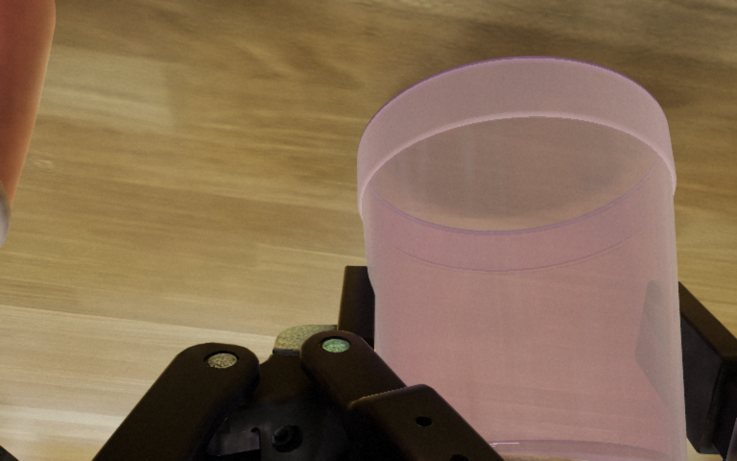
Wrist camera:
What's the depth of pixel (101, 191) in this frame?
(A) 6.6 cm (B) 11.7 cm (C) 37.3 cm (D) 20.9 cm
(D)
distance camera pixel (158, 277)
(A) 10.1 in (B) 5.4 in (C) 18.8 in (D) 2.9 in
(A)
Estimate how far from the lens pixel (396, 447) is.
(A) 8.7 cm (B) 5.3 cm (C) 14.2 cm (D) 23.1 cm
(A)
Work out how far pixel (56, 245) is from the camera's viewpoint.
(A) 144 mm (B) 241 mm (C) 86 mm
(B)
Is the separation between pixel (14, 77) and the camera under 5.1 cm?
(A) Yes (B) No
(B)
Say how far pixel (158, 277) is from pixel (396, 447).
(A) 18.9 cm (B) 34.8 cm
(A)
